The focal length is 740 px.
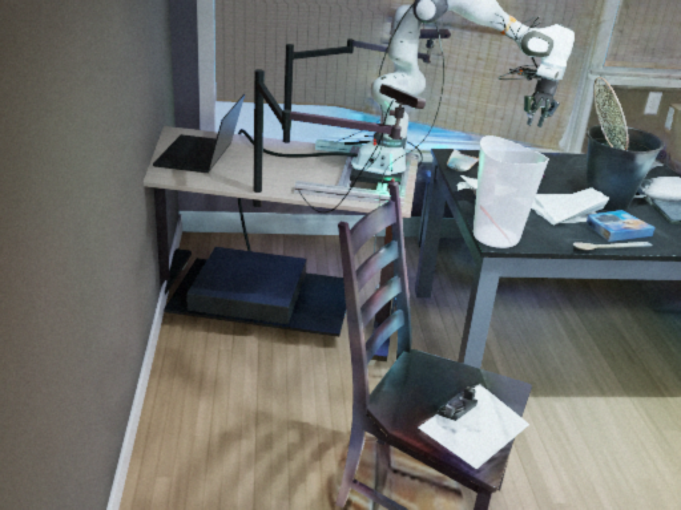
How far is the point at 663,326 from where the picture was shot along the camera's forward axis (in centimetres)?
355.6

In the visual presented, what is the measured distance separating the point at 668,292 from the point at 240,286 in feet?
7.324

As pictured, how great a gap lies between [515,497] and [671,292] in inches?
71.73

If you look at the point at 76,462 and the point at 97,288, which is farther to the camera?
the point at 97,288

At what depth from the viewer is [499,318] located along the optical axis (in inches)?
138.53

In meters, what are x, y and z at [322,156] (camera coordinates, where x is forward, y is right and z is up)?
(3.018, -0.074, 0.407)

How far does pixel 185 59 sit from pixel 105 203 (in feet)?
5.356

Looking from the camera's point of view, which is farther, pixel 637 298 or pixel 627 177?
pixel 637 298

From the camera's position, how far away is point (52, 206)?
1.637 m

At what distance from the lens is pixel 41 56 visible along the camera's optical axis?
1.538 meters

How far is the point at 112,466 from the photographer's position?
2.355 m

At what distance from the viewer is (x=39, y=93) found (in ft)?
5.006

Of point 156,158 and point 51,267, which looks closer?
point 51,267

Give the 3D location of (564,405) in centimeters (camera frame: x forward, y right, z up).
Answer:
(299.2, 91.2, -61.4)

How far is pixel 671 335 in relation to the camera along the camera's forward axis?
11.452 ft

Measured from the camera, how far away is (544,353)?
3.292m

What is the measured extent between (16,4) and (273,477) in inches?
68.95
